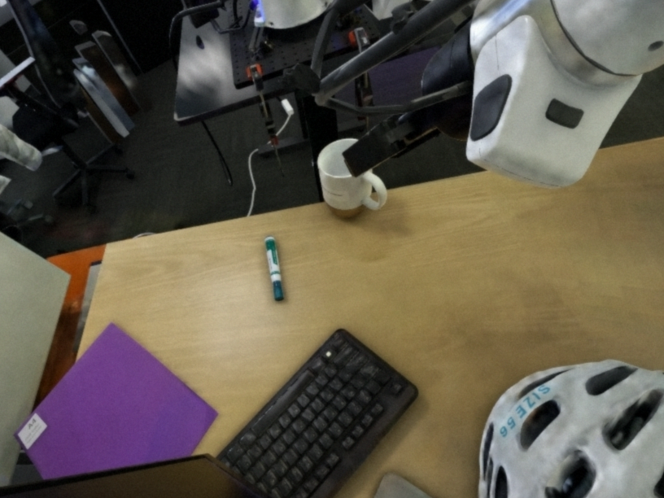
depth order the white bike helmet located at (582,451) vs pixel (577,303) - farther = pixel (577,303)
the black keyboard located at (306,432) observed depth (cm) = 42.2
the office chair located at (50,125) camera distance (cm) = 149.0
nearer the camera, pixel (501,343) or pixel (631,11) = pixel (631,11)
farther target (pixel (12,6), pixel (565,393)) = pixel (12,6)
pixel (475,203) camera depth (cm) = 63.2
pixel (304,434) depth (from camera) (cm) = 42.0
